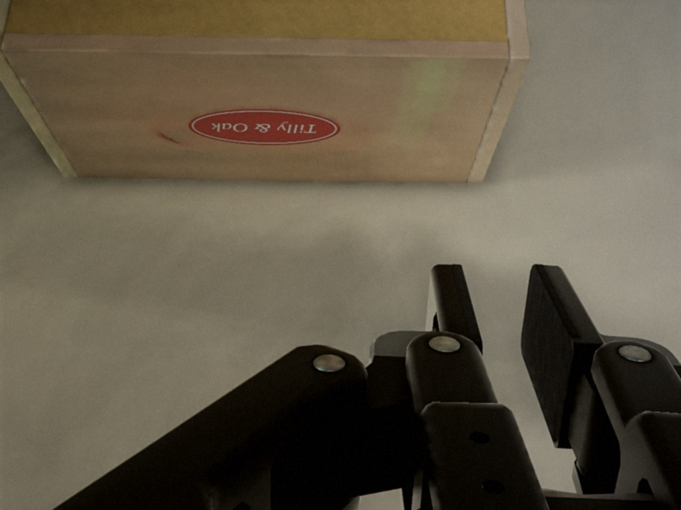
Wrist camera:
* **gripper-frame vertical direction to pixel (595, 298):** down
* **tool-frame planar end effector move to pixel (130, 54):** 8 centimetres left, 5 centimetres up
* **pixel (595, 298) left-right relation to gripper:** right
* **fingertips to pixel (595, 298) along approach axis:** 5 centimetres
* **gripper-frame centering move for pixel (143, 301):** 9 centimetres left, 2 centimetres down
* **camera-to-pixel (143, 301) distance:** 22 centimetres
